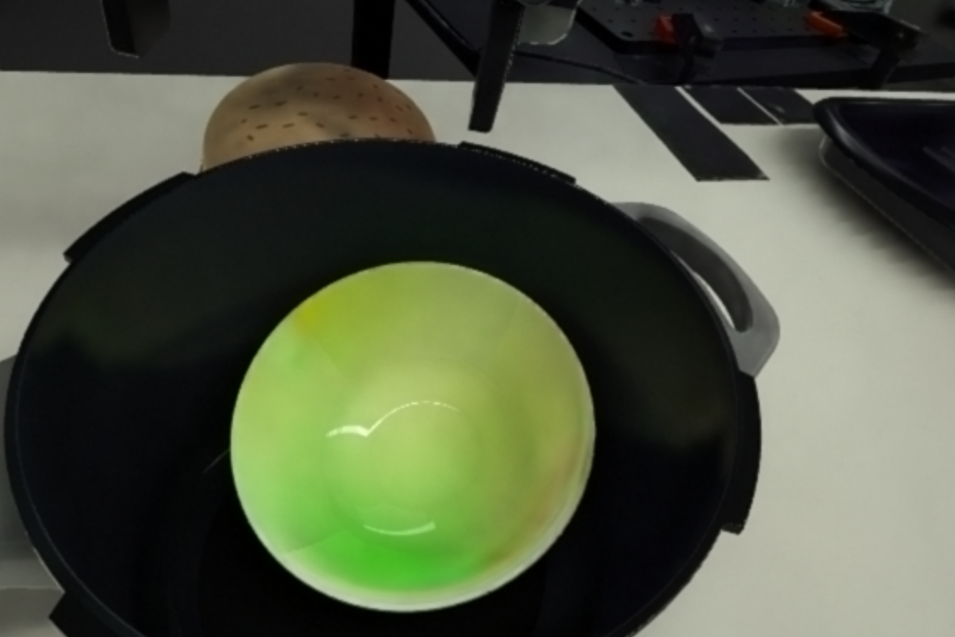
[request] What gripper opening do I need for the light green bowl at (408, 372) (inches)?
[reply] 3.2
